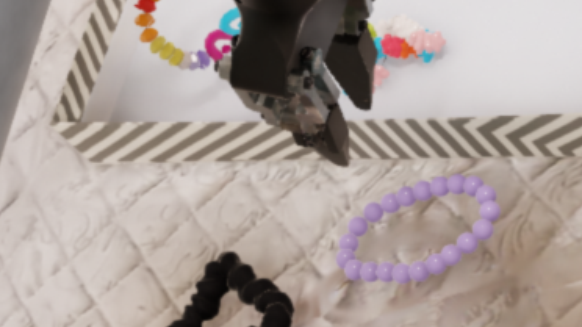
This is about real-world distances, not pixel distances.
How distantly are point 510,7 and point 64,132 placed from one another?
240 millimetres

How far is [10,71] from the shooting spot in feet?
1.736

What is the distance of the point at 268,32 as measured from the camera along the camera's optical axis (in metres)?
1.048

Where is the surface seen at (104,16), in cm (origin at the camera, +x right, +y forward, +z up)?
(-9.8, 137.3, 7.7)

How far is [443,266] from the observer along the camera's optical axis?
46.99 inches

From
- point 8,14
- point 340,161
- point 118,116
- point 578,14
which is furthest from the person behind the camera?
point 118,116

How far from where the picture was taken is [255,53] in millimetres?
1052

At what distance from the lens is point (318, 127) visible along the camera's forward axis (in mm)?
1094

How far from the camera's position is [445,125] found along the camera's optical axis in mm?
1203

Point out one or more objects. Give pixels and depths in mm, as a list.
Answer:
- purple beaded bracelet [346,247]: 1228 mm
- multicolour heart-link beaded bracelet [182,63]: 1311 mm
- black scrunchie [251,288]: 1236 mm
- multicolour twisted bracelet [418,41]: 1263 mm

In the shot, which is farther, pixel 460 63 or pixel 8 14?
pixel 460 63

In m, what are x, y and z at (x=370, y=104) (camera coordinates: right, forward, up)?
(0.035, 1.171, 0.027)

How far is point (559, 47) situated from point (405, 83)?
0.082 m

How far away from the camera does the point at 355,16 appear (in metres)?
1.114

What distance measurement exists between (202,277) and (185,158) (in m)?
0.085

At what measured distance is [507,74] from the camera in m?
1.243

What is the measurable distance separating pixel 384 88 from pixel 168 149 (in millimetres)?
117

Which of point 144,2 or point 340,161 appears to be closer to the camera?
point 340,161
